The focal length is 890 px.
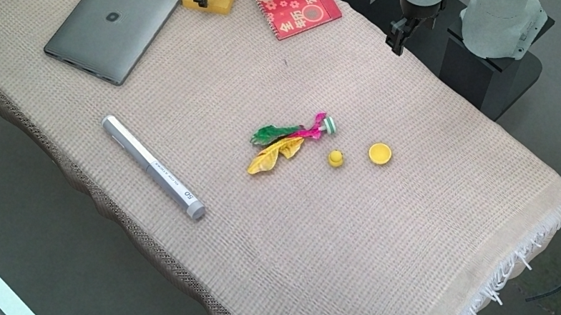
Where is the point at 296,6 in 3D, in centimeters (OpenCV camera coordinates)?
(3.9, -36.8, 216.6)

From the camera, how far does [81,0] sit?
85.57 inches

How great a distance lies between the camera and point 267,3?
2.171 m

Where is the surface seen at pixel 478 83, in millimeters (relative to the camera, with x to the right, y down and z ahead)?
(486, -183, 2165)

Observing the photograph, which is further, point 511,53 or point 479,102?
point 479,102

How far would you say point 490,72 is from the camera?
209.6 centimetres

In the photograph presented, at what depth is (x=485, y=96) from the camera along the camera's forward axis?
218.9cm

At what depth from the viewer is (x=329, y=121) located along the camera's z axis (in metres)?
1.982

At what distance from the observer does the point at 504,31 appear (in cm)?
201.6

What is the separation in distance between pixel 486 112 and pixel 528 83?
49.0 centimetres

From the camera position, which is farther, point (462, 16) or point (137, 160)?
point (462, 16)

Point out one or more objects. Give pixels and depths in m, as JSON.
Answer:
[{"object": "long silver tube", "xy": [187, 203], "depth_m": 1.893}, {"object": "red calendar", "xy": [288, 10], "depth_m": 2.162}, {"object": "grey laptop", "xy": [124, 28], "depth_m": 2.132}, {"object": "colourful feather shuttlecock", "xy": [286, 145], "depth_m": 1.973}]

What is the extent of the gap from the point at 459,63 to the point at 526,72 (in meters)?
0.661

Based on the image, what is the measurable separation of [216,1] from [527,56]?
112.0 cm

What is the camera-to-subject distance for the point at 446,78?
226.5 cm

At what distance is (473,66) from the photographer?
2.135 m

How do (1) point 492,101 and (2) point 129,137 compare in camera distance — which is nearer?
(2) point 129,137

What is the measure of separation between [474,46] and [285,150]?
1.717 feet
